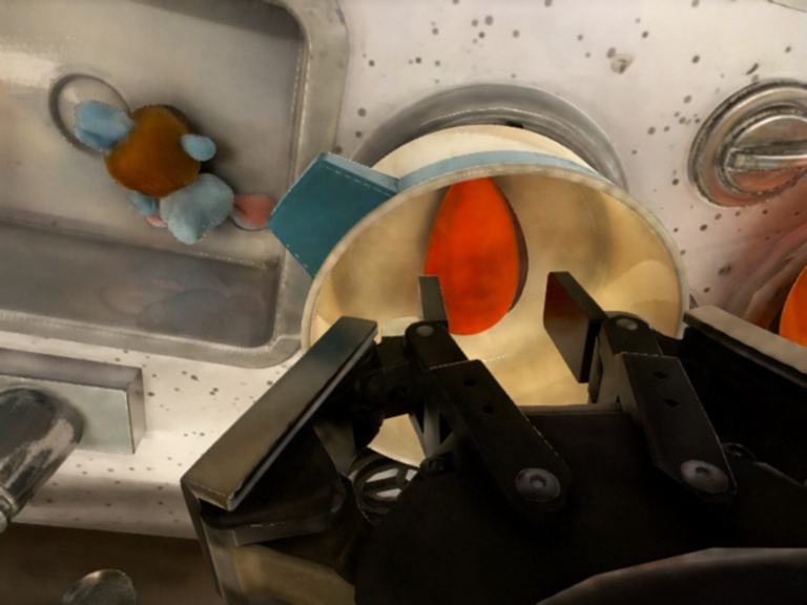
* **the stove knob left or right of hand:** right
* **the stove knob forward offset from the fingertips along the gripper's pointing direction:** 3.5 cm
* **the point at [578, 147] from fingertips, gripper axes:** right 3.8 cm; up 4.4 cm; forward 4.0 cm
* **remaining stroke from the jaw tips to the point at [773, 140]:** 4.1 cm
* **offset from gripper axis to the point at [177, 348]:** left 14.6 cm; down 5.9 cm
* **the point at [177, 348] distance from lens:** 25.1 cm
